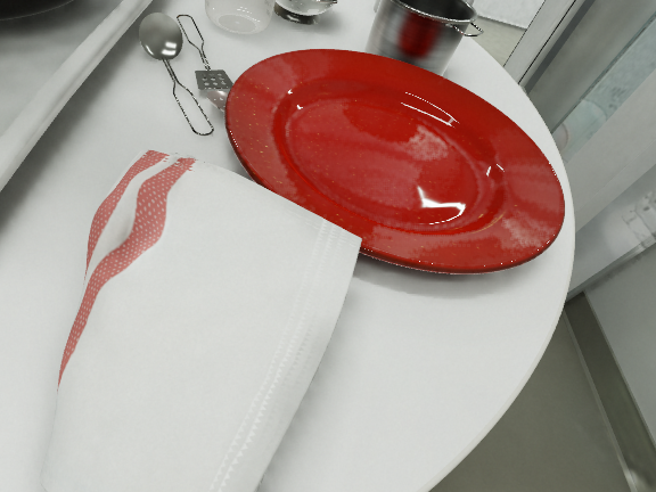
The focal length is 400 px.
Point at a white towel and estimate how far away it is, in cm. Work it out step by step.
Pixel: (229, 306)
Edge pixels: (76, 314), (318, 366)
Apparent size = sqrt((318 - 76)^2 + (366 - 314)^2) = 248 px
Physical size ≈ 9.9 cm
Distance from the camera = focal length * physical size / apparent size = 400 * 9.9 / 248 = 16.0 cm
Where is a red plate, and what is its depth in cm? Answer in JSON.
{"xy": [367, 113], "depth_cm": 35.2}
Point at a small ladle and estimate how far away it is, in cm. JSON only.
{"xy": [170, 41], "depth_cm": 34.8}
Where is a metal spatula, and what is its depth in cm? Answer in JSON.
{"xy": [201, 83], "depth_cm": 32.3}
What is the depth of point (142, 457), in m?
0.122
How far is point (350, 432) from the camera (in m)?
0.178
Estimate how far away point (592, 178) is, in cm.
97.6
